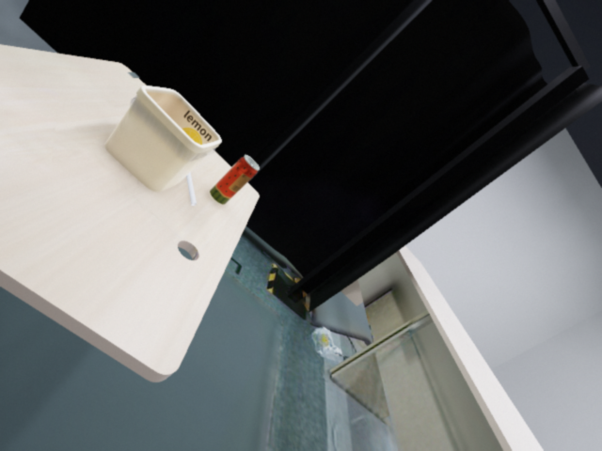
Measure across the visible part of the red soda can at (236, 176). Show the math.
Real size ≈ 15.2 cm
Edges: (213, 200), (253, 160)
Apparent size = √((253 − 213)² + (200 − 160)²) = 57 px
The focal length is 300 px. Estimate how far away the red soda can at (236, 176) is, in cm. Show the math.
Distance = focal length × real size / apparent size = 300 × 15.2 / 57 = 80.0 cm
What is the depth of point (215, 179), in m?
0.924
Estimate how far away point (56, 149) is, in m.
0.518
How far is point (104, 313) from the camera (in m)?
0.396
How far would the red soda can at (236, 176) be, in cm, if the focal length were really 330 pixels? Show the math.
Distance = focal length × real size / apparent size = 330 × 15.2 / 57 = 88.0 cm
